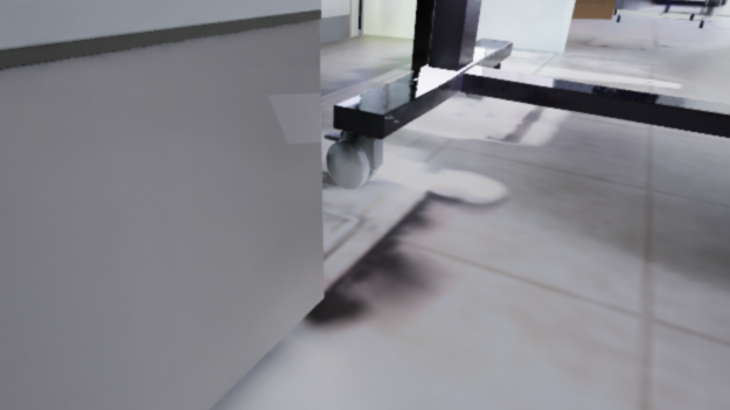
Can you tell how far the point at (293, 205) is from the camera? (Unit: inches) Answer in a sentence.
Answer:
It's about 12.7 in away.
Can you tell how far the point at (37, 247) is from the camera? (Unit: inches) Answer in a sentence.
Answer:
It's about 7.0 in away.
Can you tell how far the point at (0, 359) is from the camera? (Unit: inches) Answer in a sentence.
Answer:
It's about 7.0 in away.
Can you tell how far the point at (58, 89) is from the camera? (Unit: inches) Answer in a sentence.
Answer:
It's about 6.7 in away.
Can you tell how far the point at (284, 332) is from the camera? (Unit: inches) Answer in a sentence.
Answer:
It's about 14.0 in away.
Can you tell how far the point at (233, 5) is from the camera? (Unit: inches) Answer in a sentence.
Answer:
It's about 9.0 in away.
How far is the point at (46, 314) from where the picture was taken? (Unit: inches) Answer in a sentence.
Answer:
That's 7.4 in.
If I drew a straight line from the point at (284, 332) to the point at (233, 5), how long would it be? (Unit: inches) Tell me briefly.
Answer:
Roughly 9.1 in in a straight line.
